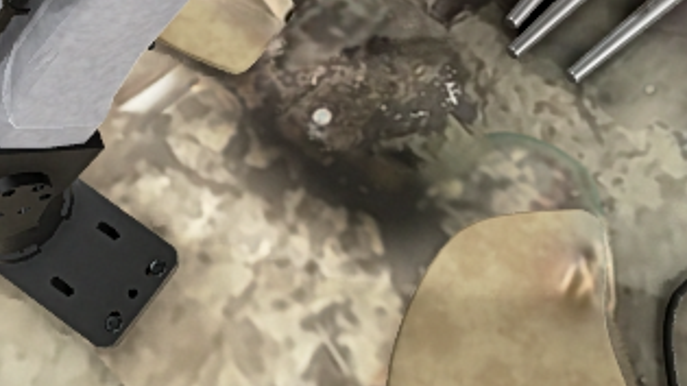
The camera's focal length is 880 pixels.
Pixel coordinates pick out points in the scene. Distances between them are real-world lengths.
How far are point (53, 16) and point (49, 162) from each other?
Best guess: 9.2 cm.
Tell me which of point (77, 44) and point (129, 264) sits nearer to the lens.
Point (77, 44), by the look of it.
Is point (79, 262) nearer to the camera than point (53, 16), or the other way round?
Pretty sure it's point (53, 16).
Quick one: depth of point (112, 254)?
Somewhere near 51.1 cm.
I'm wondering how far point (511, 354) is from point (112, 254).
Estimated: 24.1 cm.
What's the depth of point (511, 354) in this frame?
52.9 cm, roughly.
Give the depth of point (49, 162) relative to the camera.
I'd say 40.2 cm.
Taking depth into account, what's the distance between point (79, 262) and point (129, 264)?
It's about 2.9 cm.
